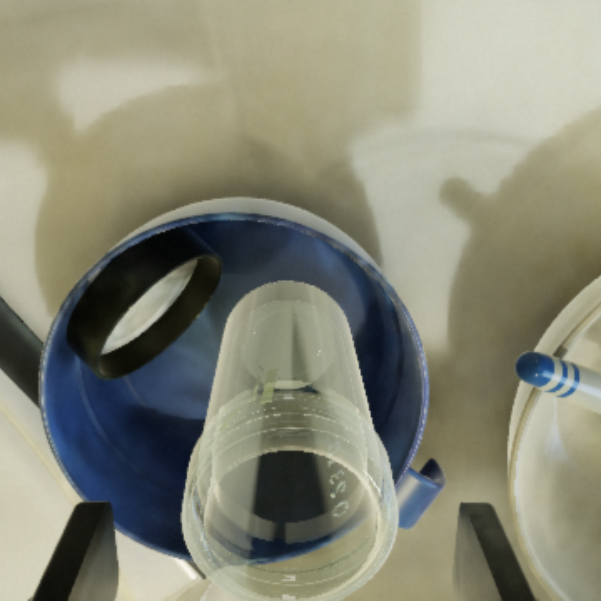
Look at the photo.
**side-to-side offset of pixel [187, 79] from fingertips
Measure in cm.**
left 3.0 centimetres

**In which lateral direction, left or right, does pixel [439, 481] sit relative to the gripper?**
right

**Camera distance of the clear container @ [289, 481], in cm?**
20.1 centimetres

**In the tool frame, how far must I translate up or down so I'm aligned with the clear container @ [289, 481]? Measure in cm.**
down 1.6 centimetres

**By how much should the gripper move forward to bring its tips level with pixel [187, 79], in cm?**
10.0 centimetres

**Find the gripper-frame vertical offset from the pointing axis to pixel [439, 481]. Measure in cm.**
down 3.0 centimetres

